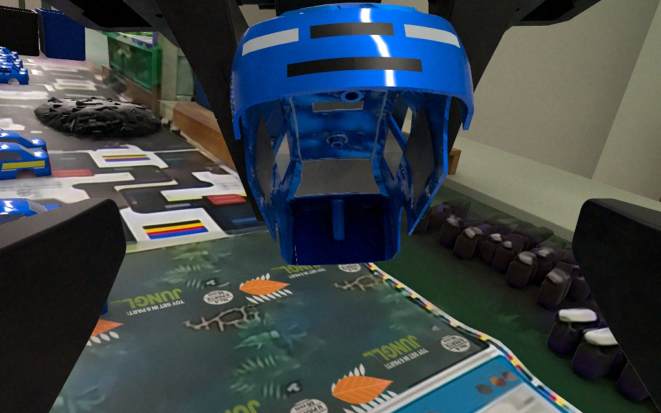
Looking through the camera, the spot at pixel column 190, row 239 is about 18.4 inches away.
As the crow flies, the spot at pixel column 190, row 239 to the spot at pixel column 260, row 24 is 16.5 inches.
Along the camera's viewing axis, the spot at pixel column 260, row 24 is 3.1 inches out.
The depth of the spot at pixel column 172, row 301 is 14.3 inches.
